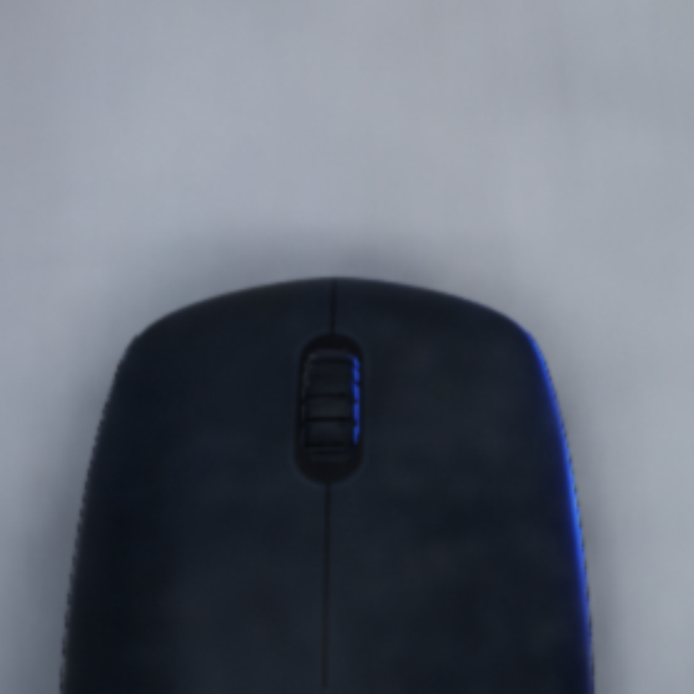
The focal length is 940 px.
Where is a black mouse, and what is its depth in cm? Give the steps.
Location: (340, 612)
Edge pixels: (64, 615), (588, 615)
Size in pixels = 588 - 64 = 524 px
True size ≈ 5.9 cm
Depth = focal length * true size / size in pixels = 940 * 5.9 / 524 = 10.6 cm
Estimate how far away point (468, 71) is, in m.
0.15
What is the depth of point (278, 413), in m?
0.11
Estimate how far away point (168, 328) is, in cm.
12.3
